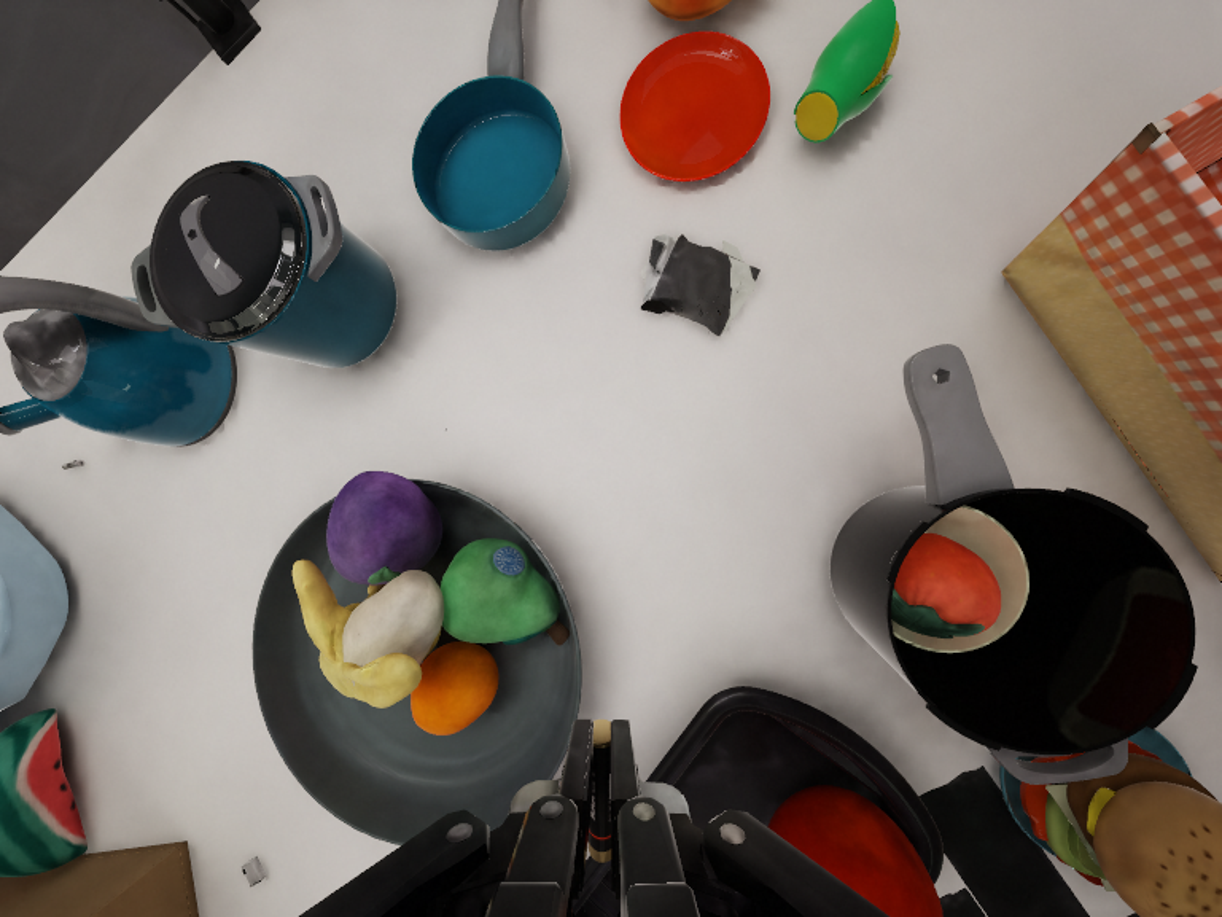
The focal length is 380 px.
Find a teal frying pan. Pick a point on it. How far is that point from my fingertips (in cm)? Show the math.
Where the fingertips would meet: at (602, 751), depth: about 12.7 cm
Teal frying pan: at (476, 171), depth: about 29.4 cm
Forward = object depth - fingertip depth = 29.4 - 12.7 = 16.7 cm
Right of the fingertips: about -10.2 cm
Down from the fingertips: about -32.3 cm
Total distance = sqrt(forward^2 + right^2 + down^2) = sqrt(16.7^2 + (-10.2)^2 + (-32.3)^2) = 37.8 cm
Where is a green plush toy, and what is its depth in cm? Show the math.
Position in the image: (478, 575)
Edges: (440, 589), (556, 593)
Apparent span = sqrt((556 - 440)^2 + (593 - 589)^2) = 116 px
True span: about 7.3 cm
Depth = focal length * true span / apparent span = 380 * 7.3 / 116 = 23.9 cm
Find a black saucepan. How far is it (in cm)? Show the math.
Position in the image: (1132, 623)
Edges: (905, 681), (1083, 491)
Apparent span = sqrt((1083 - 905)^2 + (681 - 491)^2) = 260 px
True span: about 12.1 cm
Depth = focal length * true span / apparent span = 380 * 12.1 / 260 = 17.7 cm
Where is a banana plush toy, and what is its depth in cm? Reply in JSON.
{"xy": [385, 623], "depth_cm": 21.0}
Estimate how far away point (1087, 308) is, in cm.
19.9
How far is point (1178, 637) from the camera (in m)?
0.157
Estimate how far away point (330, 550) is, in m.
0.218
